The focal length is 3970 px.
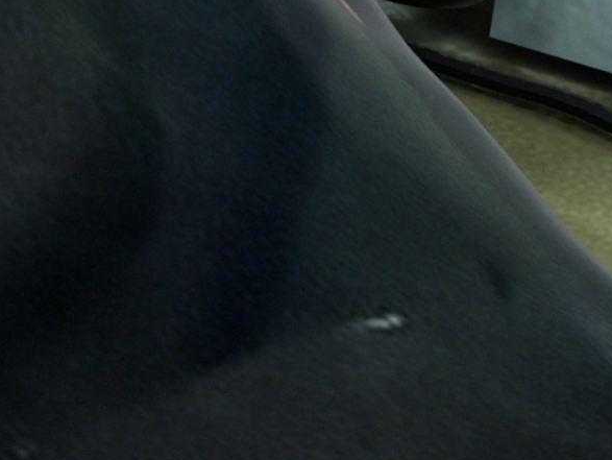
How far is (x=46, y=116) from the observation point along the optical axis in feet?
2.29

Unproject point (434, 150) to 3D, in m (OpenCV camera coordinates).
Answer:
(0.025, -0.015, 0.767)

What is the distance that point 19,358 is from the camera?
2.210ft

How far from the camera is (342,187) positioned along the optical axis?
2.401 ft

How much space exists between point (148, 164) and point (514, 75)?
24.8 centimetres

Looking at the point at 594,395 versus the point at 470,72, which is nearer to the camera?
the point at 594,395

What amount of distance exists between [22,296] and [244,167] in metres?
0.06

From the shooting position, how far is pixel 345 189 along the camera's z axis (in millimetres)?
732

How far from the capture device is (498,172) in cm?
78.9

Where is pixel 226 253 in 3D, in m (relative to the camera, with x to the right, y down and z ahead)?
(-0.014, 0.004, 0.703)

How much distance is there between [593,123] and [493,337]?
0.709ft

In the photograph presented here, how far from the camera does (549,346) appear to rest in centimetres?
72.5

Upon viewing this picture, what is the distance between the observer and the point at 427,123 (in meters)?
0.78

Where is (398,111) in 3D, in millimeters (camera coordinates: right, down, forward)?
(18, -23, 770)

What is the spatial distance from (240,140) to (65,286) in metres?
0.05

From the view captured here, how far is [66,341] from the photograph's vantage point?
679 millimetres

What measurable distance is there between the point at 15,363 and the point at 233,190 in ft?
0.20

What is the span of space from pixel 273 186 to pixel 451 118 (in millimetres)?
86

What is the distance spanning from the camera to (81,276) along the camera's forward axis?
0.69m
